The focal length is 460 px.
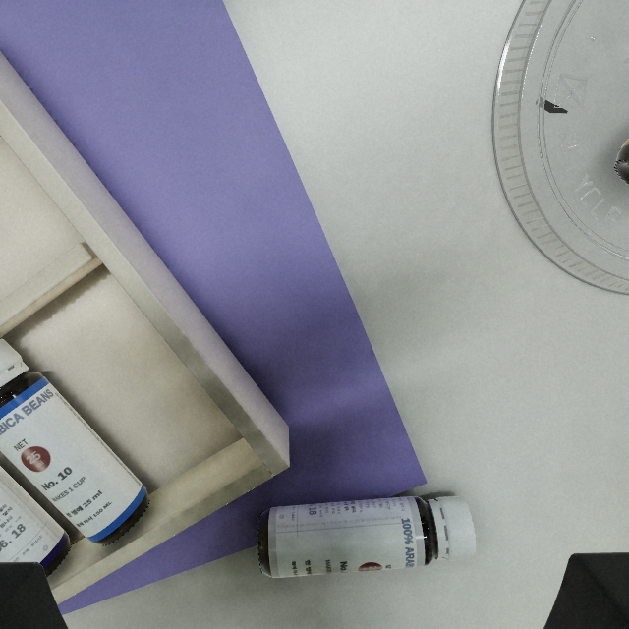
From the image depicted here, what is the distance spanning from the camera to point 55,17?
0.448ft

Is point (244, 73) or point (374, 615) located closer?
point (244, 73)

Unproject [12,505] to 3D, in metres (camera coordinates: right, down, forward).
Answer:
(-0.108, 0.068, 0.164)

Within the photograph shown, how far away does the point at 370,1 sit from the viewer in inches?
5.37

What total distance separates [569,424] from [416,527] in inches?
2.78

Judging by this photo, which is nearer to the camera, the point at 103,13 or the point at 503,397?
the point at 103,13

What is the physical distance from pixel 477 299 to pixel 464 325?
0.41 inches

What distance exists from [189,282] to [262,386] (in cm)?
4.6

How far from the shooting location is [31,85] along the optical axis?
0.142 m

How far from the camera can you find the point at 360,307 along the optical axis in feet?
0.532

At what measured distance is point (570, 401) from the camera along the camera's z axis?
0.172m

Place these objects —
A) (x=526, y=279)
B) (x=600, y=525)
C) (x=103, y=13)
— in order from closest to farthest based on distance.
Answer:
(x=103, y=13)
(x=526, y=279)
(x=600, y=525)

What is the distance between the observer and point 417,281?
160 mm

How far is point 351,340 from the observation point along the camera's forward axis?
0.164 meters

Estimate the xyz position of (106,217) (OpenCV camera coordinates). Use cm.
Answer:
(-6.0, -2.8, 13.3)

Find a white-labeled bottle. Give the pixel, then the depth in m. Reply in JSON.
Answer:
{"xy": [28, 419], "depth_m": 0.147}

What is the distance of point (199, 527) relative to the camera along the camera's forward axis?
186mm

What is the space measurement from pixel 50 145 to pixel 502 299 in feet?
0.491
